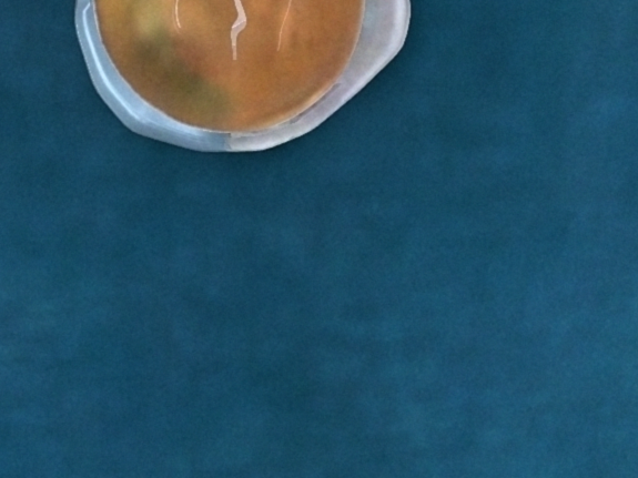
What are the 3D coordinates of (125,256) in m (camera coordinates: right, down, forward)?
(-0.061, 0.006, 0.316)

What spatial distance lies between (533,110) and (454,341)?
79 millimetres

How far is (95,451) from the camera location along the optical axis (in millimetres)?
335

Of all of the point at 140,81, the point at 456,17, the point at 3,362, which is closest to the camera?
the point at 140,81

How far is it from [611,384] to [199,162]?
0.508 feet

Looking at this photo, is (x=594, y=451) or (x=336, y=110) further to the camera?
(x=594, y=451)

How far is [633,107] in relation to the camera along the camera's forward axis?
1.010 feet

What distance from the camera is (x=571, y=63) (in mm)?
303

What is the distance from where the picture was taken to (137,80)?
10.53 inches

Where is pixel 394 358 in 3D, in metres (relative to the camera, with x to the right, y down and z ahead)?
(0.025, 0.039, 0.329)

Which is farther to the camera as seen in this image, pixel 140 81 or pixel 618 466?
pixel 618 466

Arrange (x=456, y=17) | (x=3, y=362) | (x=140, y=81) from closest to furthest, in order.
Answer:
(x=140, y=81) → (x=456, y=17) → (x=3, y=362)

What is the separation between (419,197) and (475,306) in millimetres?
41

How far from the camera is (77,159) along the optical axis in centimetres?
30.6

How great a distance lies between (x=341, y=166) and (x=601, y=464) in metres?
0.14

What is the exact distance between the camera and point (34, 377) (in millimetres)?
327

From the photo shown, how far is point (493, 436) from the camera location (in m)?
0.34

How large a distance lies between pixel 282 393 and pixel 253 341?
2.1cm

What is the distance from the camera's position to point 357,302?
1.060ft

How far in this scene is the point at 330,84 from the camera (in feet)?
0.91

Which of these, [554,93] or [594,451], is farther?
[594,451]

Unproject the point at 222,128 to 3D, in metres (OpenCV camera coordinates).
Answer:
(-0.027, -0.031, 0.276)

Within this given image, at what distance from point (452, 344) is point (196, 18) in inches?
5.51
